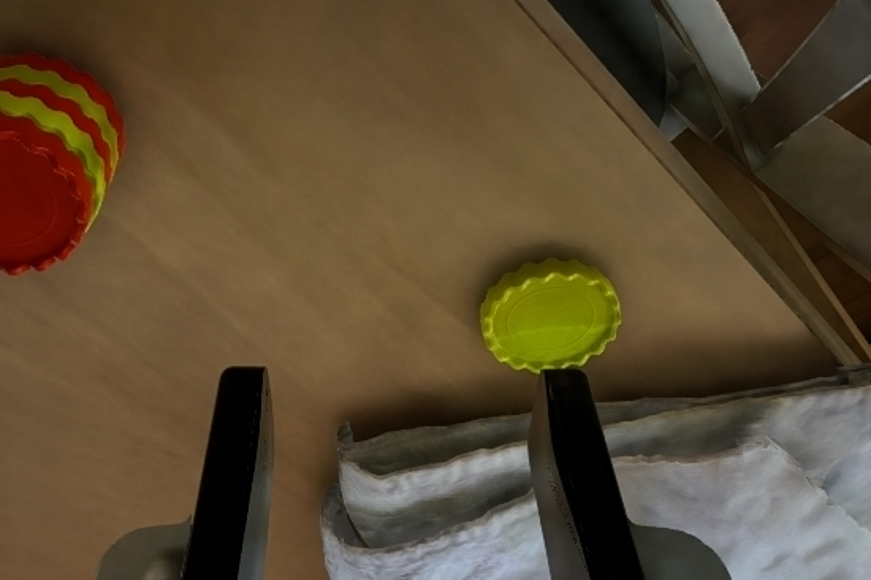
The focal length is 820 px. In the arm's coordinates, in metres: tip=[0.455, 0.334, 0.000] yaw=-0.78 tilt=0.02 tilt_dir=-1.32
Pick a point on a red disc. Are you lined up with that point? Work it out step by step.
Red disc: pixel (41, 208)
Where the gripper would land: (387, 207)
Gap right in the image ≈ -0.061 m
Gap up in the image ≈ 0.022 m
Image right, in the arm's axes = (cos(yaw), sin(yaw)) = (cos(-0.78), sin(-0.78)) = (0.711, -0.703)
Image up, in the arm's axes = (-sin(yaw), cos(yaw)) = (0.703, 0.711)
Move = gap right * image right + gap up * image up = -0.061 * (0.711, -0.703) + 0.022 * (0.703, 0.711) = (-0.028, 0.059) m
New position = tip + move = (0.455, 0.334) + (-0.028, 0.059) = (0.427, 0.393) m
Length of the move = sqrt((-0.028)^2 + 0.059^2) = 0.065 m
Lined up (within 0.02 m)? 0.065 >= 0.02, so no
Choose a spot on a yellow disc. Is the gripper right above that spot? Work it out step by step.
Yellow disc: pixel (529, 333)
Where the gripper would land: (387, 207)
Gap right in the image ≈ 0.034 m
Gap up in the image ≈ -0.035 m
Image right, in the arm's axes = (cos(yaw), sin(yaw)) = (cos(-0.78), sin(-0.78)) = (0.711, -0.703)
Image up, in the arm's axes = (-sin(yaw), cos(yaw)) = (0.703, 0.711)
Move = gap right * image right + gap up * image up = 0.034 * (0.711, -0.703) + (-0.035) * (0.703, 0.711) = (0.000, -0.049) m
New position = tip + move = (0.455, 0.334) + (0.000, -0.049) = (0.455, 0.285) m
Length of the move = sqrt(0.000^2 + (-0.049)^2) = 0.049 m
Lined up (within 0.02 m)? 0.049 >= 0.02, so no
